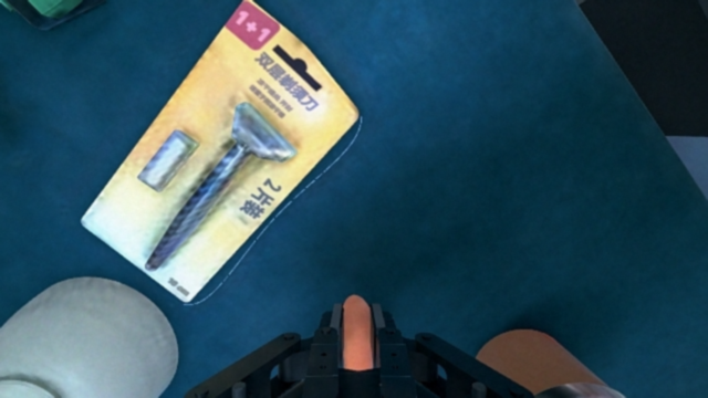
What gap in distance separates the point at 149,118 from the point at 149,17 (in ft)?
0.20

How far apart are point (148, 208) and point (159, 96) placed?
0.07 meters

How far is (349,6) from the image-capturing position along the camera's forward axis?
0.19 m

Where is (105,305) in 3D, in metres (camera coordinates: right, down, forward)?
(-0.169, 0.073, 0.213)

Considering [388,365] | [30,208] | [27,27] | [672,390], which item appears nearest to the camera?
[388,365]

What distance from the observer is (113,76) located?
0.661 feet

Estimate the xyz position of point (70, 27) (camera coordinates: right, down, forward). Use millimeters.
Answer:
(-177, -107, 195)

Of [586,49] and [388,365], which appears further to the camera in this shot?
[586,49]

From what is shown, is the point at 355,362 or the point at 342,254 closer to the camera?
the point at 355,362

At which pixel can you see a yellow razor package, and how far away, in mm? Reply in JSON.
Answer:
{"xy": [178, 177], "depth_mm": 209}

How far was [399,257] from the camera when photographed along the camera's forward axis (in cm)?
22.9

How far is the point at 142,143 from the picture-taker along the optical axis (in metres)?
0.20

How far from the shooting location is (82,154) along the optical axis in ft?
0.70

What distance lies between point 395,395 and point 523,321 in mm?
182

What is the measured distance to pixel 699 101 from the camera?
23.4cm

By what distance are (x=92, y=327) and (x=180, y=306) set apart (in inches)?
2.04

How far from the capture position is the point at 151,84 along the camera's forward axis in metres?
0.20

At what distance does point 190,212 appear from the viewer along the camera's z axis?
0.659 feet
